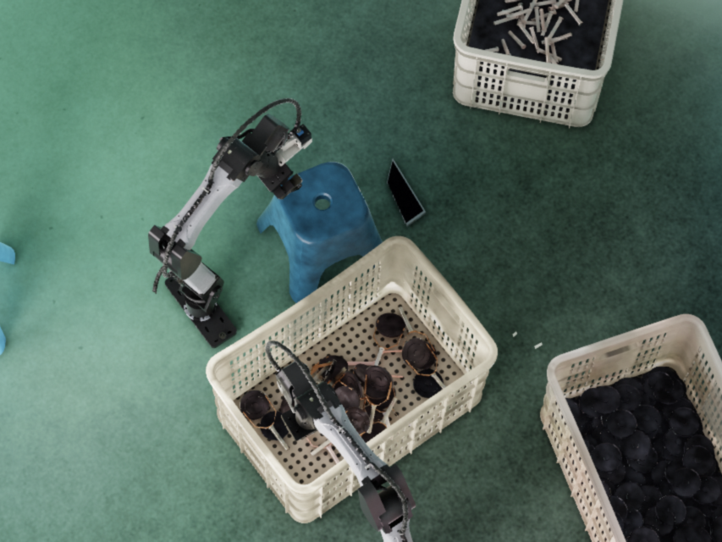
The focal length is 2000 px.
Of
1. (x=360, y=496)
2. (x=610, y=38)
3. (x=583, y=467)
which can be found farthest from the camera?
(x=610, y=38)

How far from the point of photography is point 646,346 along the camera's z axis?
428.3 centimetres

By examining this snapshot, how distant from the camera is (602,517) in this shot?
4148 mm

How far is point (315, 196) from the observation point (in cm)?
437.5

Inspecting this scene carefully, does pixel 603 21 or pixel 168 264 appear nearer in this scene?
pixel 168 264

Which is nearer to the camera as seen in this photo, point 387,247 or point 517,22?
point 387,247

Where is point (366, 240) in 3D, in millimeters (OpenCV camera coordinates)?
(13, -66, 4415)

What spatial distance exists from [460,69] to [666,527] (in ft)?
3.71

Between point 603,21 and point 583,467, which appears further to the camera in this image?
point 603,21

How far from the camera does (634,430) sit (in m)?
4.36

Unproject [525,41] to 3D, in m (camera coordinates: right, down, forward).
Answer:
(0.385, -0.537, 4.684)

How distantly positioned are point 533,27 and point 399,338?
81.1cm

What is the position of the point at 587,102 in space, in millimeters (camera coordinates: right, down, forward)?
(519, -387, 4576)

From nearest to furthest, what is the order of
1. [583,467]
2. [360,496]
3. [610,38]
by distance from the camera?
[360,496] → [583,467] → [610,38]

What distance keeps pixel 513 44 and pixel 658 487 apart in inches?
43.28

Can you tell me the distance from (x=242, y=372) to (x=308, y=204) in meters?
0.40

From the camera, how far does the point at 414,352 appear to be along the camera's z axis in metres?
4.42

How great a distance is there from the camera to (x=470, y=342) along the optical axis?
4.30 meters

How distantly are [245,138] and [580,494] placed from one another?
104.5 centimetres

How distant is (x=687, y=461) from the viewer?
4.33 m

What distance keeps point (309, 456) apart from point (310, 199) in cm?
56.1

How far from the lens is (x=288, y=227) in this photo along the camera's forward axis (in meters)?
4.37

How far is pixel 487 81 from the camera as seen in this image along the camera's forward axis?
15.039 ft
